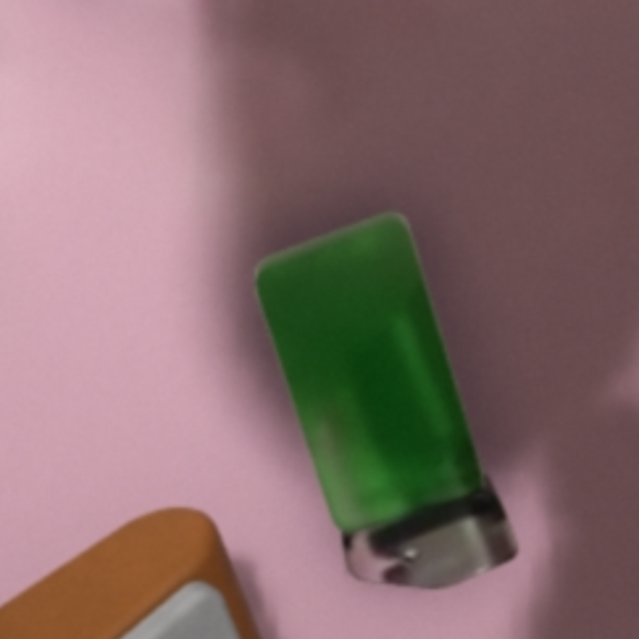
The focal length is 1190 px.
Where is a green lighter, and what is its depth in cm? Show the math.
Position in the image: (432, 524)
Opposite edges: (305, 438), (457, 385)
Apparent size = sqrt((457 - 305)^2 + (438 - 385)^2) = 161 px
Real size ≈ 2.9 cm
Depth = focal length * real size / apparent size = 1190 * 2.9 / 161 = 21.4 cm
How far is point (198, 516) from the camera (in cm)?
14.0
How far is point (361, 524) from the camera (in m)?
0.223
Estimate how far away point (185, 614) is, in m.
0.128
